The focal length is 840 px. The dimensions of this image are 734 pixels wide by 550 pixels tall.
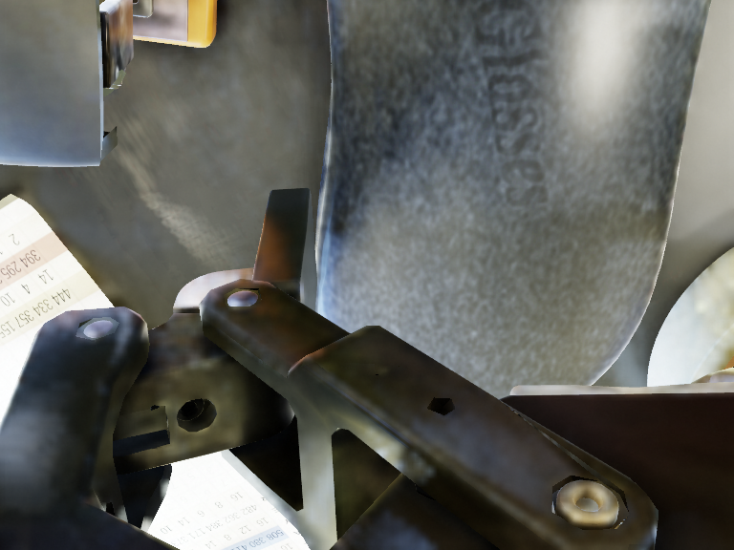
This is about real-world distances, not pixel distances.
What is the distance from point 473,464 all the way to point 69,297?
0.525 feet

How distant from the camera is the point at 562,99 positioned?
0.145 metres

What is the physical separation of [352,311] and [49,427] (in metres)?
0.086

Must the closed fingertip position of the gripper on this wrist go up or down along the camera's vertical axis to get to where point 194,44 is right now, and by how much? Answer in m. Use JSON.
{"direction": "up", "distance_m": 0.034}

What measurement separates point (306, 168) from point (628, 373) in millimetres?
107

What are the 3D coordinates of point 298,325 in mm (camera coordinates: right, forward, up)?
(-9, 108, -6)

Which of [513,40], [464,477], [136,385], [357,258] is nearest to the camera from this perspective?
[464,477]

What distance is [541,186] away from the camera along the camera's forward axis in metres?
0.153

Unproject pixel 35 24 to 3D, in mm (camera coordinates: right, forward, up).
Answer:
(-41, 105, 31)

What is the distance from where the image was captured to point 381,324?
17.2 cm

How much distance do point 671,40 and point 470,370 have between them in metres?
0.075

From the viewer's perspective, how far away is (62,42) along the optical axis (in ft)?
0.350

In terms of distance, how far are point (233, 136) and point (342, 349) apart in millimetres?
112

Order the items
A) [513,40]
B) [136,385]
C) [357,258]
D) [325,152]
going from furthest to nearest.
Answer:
1. [325,152]
2. [357,258]
3. [513,40]
4. [136,385]

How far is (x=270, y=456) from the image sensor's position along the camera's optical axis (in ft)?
0.395

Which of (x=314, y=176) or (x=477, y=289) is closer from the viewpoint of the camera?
(x=477, y=289)

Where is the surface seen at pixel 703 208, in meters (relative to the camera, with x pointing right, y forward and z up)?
(0.084, 0.209, 0.016)

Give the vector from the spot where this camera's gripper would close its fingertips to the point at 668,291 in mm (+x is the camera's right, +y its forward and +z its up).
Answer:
(46, 49, -19)

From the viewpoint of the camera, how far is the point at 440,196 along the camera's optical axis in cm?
15.5

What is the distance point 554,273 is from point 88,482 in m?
0.103

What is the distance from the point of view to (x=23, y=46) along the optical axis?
0.348ft

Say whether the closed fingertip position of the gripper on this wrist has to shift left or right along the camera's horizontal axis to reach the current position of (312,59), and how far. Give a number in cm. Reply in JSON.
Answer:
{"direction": "left", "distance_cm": 4.5}

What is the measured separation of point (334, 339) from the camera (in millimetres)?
105

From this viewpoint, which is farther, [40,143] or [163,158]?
[163,158]

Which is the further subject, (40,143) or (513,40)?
(513,40)

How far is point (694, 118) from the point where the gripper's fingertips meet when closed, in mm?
56

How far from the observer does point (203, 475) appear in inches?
9.39
